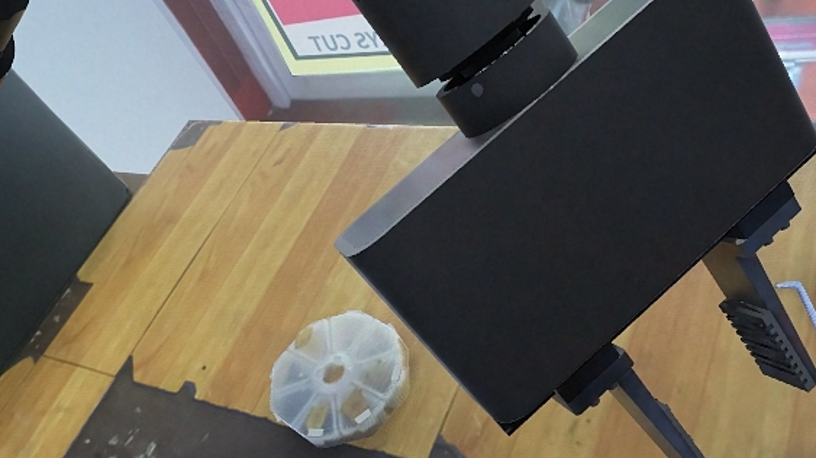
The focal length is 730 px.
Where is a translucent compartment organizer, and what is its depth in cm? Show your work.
Pixel: (332, 389)
Opposite edges: (295, 431), (389, 323)
Span in pixels = √((389 − 295)² + (431 − 323)²) = 143 px
Real span ≈ 9.8 cm
Depth = focal length × real span / span in pixels = 730 × 9.8 / 143 = 50.0 cm
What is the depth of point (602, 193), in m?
0.215
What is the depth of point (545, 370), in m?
0.223
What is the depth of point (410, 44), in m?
0.202
